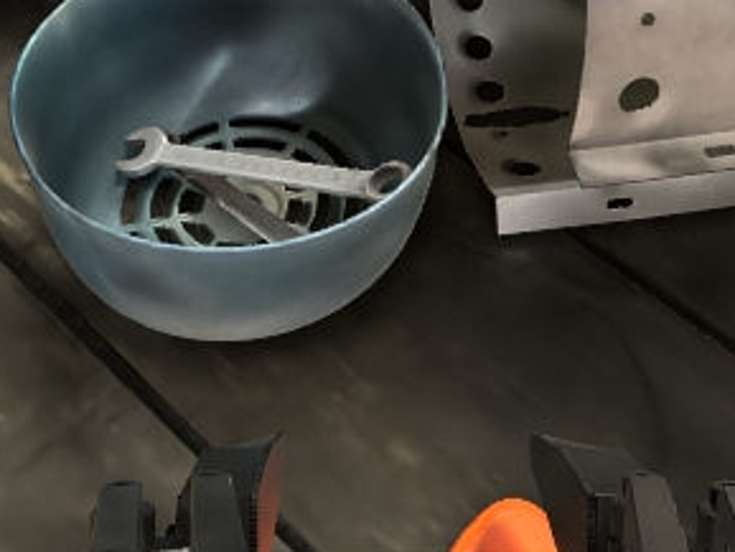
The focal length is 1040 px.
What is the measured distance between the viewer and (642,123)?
293 millimetres

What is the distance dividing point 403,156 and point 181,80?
9.5cm

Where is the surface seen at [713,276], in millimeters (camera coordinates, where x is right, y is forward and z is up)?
(124, 372, 0)

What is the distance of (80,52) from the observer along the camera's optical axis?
36.4cm

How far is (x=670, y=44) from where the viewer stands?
276 mm

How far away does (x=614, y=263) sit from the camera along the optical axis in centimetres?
37.9

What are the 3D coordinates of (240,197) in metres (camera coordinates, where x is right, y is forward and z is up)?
(-0.046, 0.375, 0.029)

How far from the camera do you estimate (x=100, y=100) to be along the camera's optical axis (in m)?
0.385

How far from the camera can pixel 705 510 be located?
0.164 meters

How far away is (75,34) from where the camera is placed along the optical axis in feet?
1.172

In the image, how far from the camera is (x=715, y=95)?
0.290 m
